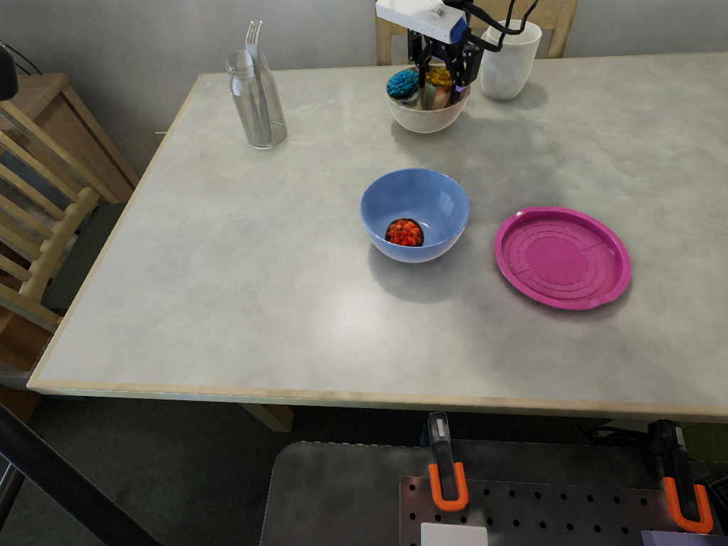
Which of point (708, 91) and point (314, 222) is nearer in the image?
point (314, 222)

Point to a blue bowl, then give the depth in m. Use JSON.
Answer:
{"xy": [429, 206], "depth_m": 0.587}

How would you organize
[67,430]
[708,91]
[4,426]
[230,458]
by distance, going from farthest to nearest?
[67,430] → [230,458] → [708,91] → [4,426]

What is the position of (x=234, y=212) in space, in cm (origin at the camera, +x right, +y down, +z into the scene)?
(-21.7, -10.1, 63.8)

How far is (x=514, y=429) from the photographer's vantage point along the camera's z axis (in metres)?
1.113

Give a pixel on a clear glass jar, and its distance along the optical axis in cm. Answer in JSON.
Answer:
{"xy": [269, 119], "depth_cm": 68.0}

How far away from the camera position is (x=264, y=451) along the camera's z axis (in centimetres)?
112.9

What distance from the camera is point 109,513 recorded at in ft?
0.951

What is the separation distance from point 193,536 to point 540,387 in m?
1.056

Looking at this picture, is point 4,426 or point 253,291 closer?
point 4,426

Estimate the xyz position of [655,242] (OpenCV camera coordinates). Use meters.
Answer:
(0.419, -0.044, 0.543)

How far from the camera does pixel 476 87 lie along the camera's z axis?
2.602ft

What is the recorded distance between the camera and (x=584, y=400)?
0.430 metres

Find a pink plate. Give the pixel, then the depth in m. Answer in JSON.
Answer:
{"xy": [554, 247], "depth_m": 0.548}

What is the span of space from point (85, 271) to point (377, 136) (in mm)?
813

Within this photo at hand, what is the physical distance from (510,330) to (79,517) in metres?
0.459

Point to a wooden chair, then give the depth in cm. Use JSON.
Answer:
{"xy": [104, 226], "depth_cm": 105.0}

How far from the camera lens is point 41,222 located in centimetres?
110.8

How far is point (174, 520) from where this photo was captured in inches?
41.22

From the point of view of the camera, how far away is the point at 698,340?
1.504 ft

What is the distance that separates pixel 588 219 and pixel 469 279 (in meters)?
0.200
